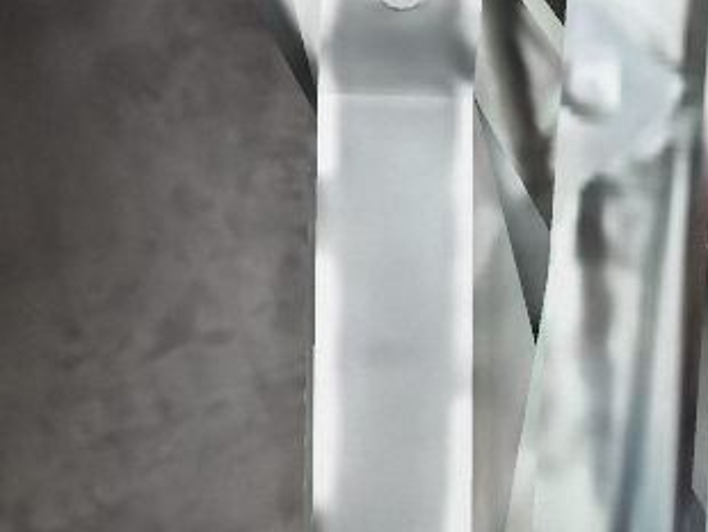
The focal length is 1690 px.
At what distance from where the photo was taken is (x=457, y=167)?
20.2 cm

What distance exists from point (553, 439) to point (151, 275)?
0.08 meters

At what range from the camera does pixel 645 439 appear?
0.654 ft

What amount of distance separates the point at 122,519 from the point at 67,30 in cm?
7.2

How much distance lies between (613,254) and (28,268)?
0.09 m

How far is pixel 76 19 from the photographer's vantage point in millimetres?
253

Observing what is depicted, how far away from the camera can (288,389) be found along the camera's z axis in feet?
0.83

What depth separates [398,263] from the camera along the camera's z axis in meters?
0.20

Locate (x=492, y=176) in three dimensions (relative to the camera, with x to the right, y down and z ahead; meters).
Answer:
(0.017, -0.011, 0.207)

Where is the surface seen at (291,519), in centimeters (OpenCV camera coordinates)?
(-0.9, 3.7, 24.8)

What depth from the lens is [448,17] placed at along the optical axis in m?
0.20

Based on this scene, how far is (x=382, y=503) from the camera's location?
196 mm

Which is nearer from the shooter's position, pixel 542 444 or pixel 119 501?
pixel 542 444

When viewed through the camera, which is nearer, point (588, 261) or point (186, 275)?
point (588, 261)

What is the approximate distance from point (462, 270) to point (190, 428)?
0.213ft

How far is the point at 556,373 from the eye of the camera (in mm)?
201
